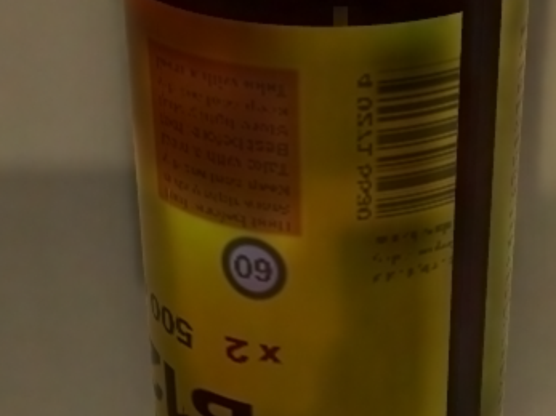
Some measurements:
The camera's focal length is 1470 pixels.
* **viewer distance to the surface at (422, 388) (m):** 0.183
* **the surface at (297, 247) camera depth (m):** 0.171
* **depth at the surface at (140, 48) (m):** 0.175
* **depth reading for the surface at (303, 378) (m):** 0.179
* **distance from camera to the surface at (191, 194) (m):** 0.175
